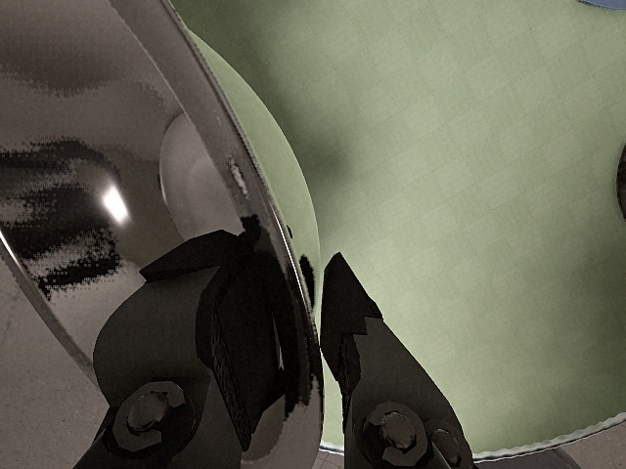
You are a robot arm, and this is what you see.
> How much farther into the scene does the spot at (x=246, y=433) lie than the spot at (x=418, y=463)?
around 3.5 centimeters
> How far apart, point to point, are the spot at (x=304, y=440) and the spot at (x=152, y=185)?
around 17.1 centimeters
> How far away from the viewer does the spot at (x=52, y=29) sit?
around 11.0 centimeters
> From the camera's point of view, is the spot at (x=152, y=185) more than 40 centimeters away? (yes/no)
no
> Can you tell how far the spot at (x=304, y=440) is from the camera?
around 6.4 centimeters
